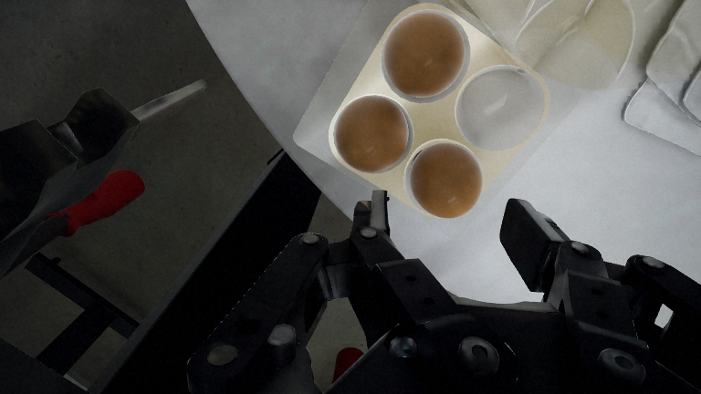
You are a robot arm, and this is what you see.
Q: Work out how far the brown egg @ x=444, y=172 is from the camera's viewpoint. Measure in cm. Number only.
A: 20.1
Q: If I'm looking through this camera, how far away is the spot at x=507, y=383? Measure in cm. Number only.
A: 6.4
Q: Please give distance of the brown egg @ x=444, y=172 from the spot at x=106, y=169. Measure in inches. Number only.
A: 6.1
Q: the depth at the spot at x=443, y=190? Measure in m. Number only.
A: 0.199
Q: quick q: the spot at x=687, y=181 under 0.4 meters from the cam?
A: Yes
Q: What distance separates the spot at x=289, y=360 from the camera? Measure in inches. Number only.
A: 3.2
